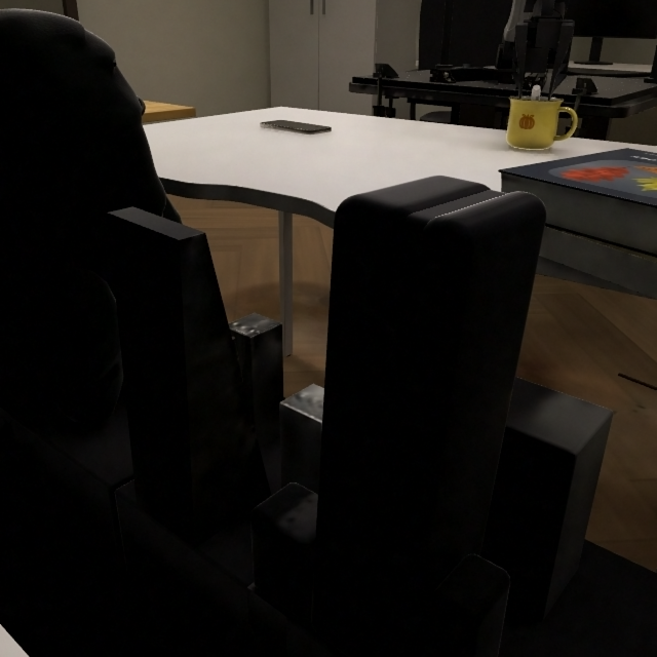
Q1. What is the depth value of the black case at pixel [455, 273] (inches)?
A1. 13.9 inches

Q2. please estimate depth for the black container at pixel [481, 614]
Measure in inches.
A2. 16.8 inches

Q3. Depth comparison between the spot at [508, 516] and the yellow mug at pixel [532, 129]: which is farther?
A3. the yellow mug at pixel [532, 129]

